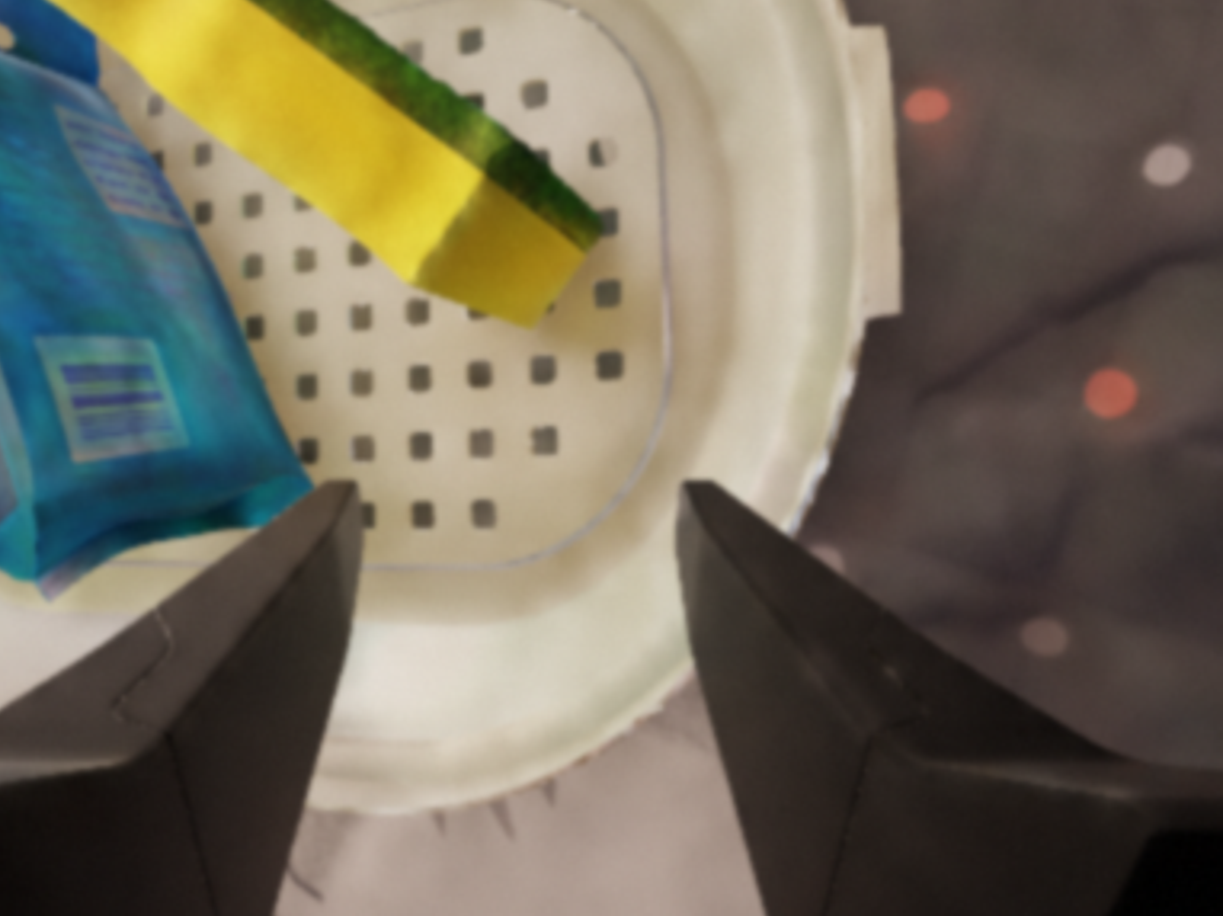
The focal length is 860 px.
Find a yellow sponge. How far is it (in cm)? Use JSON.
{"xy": [296, 100], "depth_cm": 14.3}
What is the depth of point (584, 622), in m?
0.186
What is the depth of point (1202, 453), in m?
0.165
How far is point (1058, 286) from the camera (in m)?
0.173
